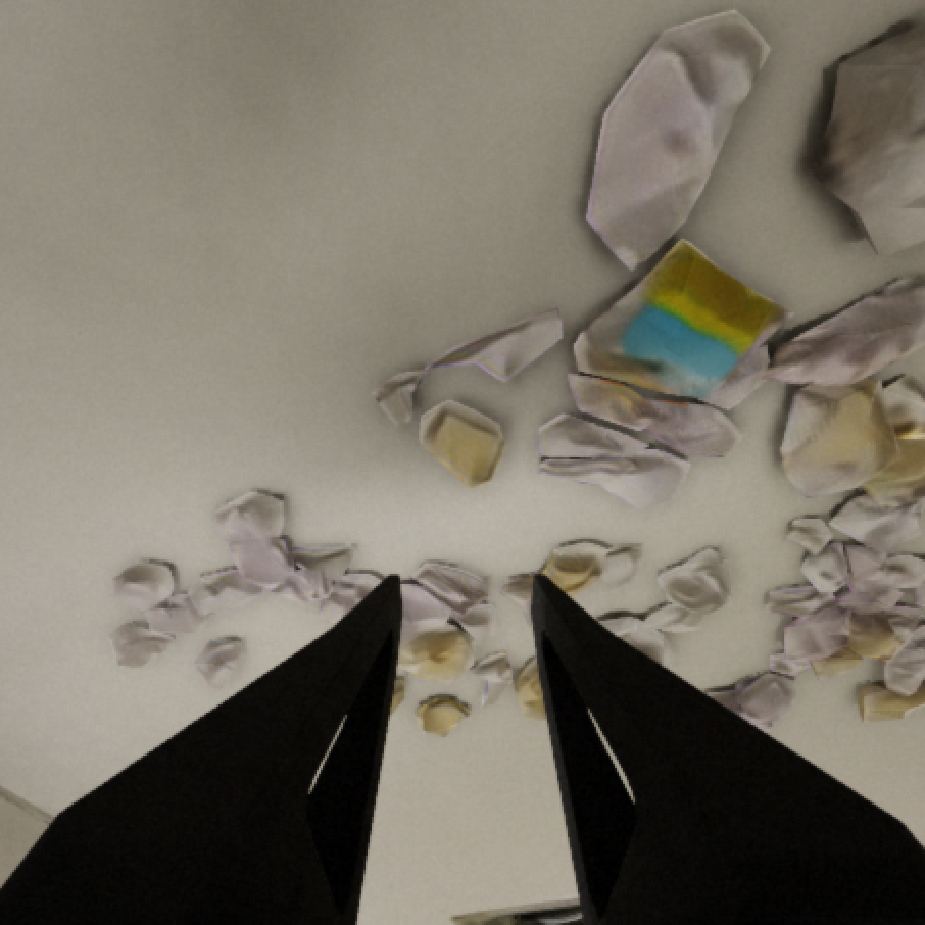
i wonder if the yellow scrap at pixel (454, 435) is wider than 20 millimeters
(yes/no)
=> yes
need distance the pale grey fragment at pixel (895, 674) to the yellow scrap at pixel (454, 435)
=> 0.245 meters
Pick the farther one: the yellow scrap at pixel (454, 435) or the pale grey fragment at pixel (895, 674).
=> the pale grey fragment
